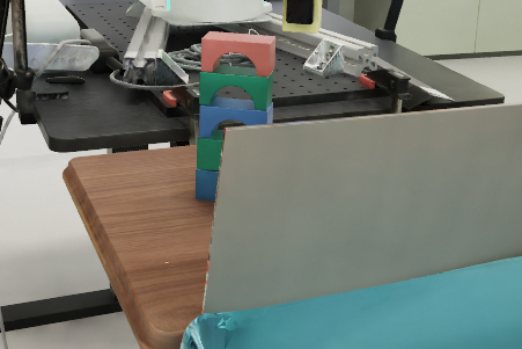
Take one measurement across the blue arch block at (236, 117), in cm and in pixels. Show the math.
Actual span ≈ 6.4 cm
Edges: (199, 117), (273, 117)
Span in pixels = 273 − 199 = 74 px
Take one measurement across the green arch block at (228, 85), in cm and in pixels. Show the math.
Actual span ≈ 6.3 cm
Edges: (199, 83), (271, 90)
Span in pixels = √((271 − 199)² + (90 − 83)²) = 72 px
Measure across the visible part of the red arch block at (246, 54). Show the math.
Actual span ≈ 6.3 cm
Edges: (201, 51), (275, 56)
Span in pixels = √((275 − 201)² + (56 − 51)²) = 74 px
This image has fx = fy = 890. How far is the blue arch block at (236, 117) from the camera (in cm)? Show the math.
Depth = focal length × actual span ÷ span in pixels = 890 × 6.4 ÷ 74 = 77.0 cm
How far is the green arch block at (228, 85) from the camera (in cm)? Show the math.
Depth = focal length × actual span ÷ span in pixels = 890 × 6.3 ÷ 72 = 77.9 cm
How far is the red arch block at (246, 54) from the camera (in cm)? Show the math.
Depth = focal length × actual span ÷ span in pixels = 890 × 6.3 ÷ 74 = 75.8 cm
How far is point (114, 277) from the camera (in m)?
0.67
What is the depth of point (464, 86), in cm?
122.5
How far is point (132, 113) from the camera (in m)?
1.05
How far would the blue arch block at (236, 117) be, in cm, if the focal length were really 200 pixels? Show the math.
Depth = focal length × actual span ÷ span in pixels = 200 × 6.4 ÷ 74 = 17.3 cm
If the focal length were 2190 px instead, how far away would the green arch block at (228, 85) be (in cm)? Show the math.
Depth = focal length × actual span ÷ span in pixels = 2190 × 6.3 ÷ 72 = 191.6 cm
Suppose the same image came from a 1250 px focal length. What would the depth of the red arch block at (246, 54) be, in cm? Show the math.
Depth = focal length × actual span ÷ span in pixels = 1250 × 6.3 ÷ 74 = 106.4 cm
